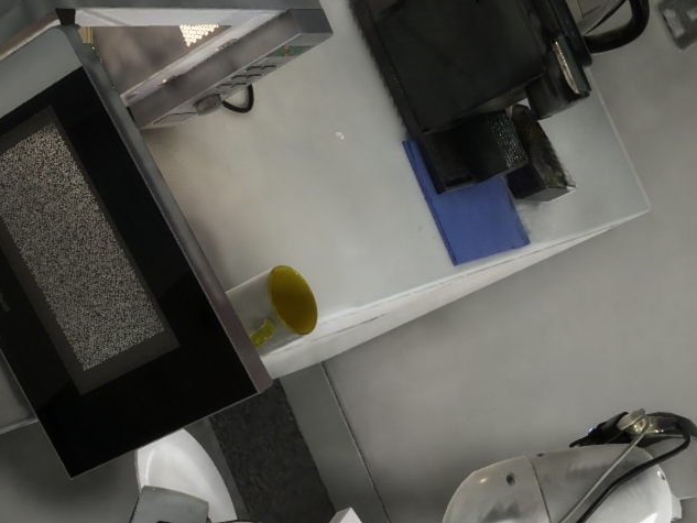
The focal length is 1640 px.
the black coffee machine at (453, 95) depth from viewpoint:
229 cm
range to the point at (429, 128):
232 cm
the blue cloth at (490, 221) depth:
243 cm
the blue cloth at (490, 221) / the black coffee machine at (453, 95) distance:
23 cm
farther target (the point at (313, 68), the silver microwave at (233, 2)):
the point at (313, 68)
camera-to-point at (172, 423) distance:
146 cm
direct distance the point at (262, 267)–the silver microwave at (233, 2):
41 cm
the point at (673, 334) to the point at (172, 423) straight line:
168 cm
